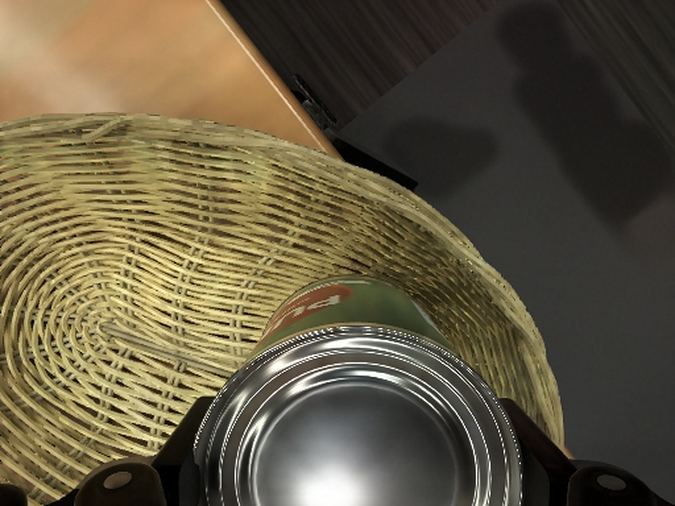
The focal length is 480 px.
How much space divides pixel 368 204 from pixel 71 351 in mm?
129

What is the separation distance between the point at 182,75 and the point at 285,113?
1.65 inches

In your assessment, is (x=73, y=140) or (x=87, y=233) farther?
(x=87, y=233)

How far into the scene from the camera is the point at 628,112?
1173 mm

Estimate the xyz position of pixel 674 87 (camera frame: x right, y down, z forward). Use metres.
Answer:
(0.822, -0.404, 1.171)

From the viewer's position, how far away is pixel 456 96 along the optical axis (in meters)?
1.167

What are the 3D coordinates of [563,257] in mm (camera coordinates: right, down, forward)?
(562, 11, 1193)

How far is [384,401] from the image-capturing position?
96 mm

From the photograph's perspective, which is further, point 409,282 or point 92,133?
point 409,282

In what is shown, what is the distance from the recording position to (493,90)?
3.828 feet

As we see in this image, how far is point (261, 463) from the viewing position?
9.7 centimetres

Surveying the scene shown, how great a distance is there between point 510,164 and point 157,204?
3.728 feet

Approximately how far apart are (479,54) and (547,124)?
0.239 m

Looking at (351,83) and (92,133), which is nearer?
(92,133)

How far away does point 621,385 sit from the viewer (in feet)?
3.984

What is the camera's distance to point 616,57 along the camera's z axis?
1165 mm

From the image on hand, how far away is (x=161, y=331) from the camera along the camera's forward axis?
18.1cm
